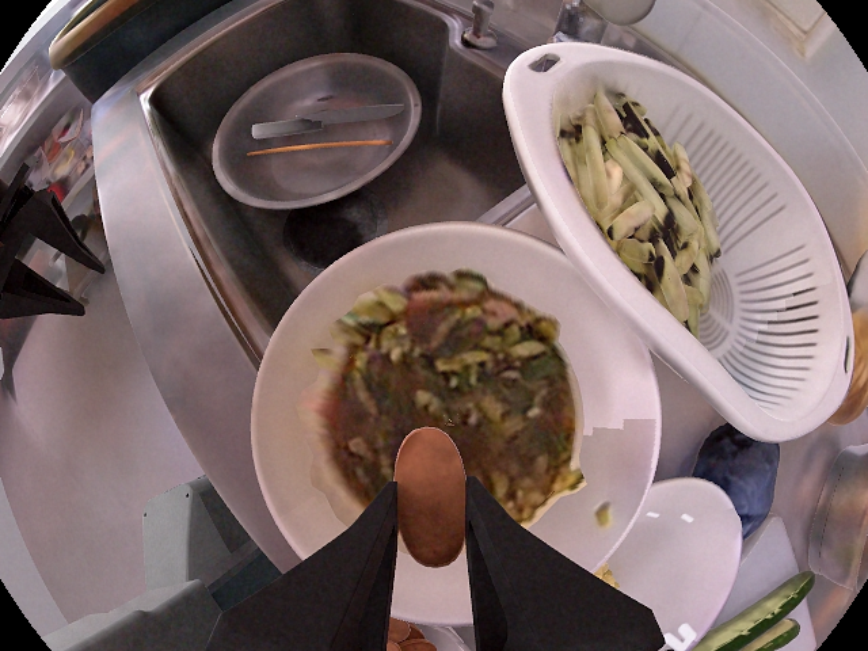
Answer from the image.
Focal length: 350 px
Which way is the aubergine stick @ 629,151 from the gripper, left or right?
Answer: right
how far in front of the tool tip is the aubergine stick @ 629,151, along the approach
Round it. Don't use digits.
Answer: nine centimetres
